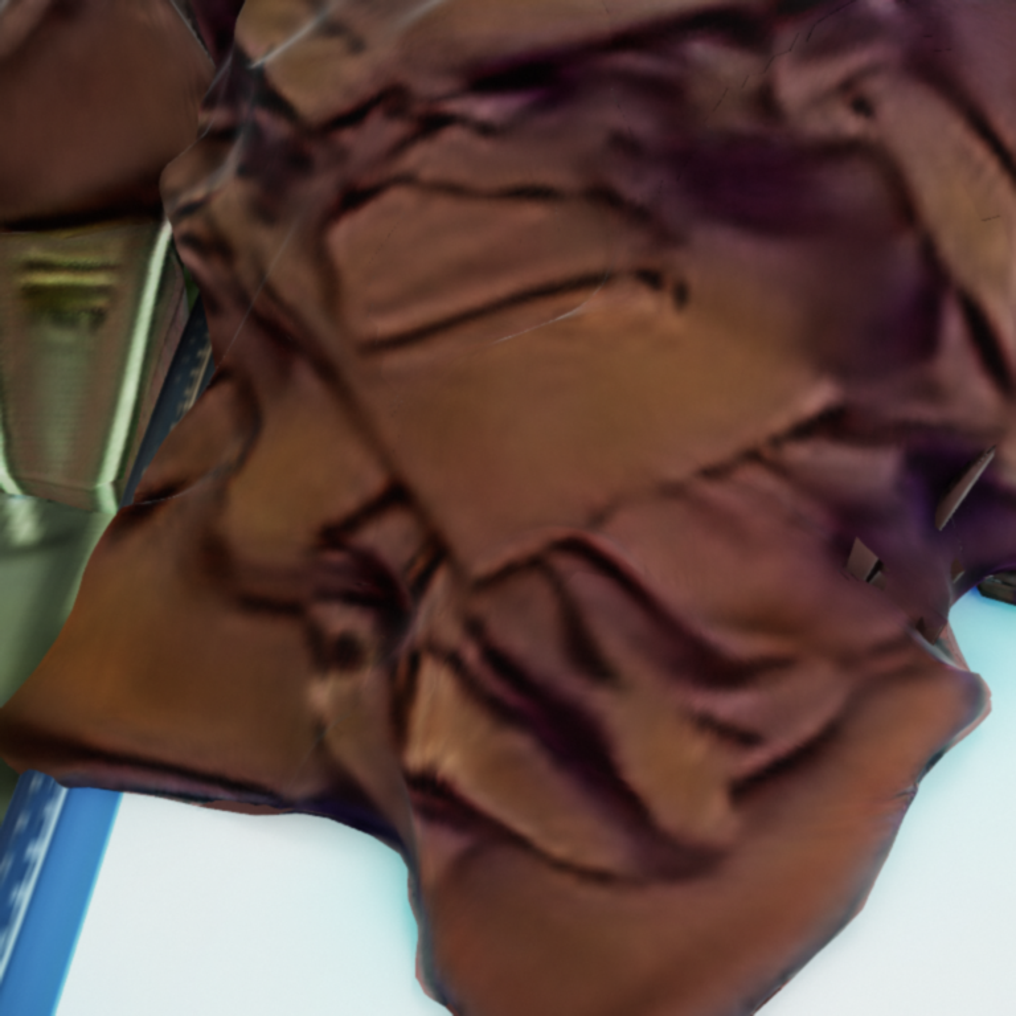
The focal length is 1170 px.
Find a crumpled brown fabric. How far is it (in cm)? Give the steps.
Pixel: (581, 724)
Edges: (348, 826), (937, 762)
Size in the image = sqrt((937 - 348)**2 + (826 - 762)**2) = 592 px
Real size ~ 11.8 cm
Distance from the camera = focal length * real size / size in the image = 1170 * 11.8 / 592 = 23.3 cm
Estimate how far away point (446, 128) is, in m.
0.295
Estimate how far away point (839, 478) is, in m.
0.227
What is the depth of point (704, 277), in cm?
25.8
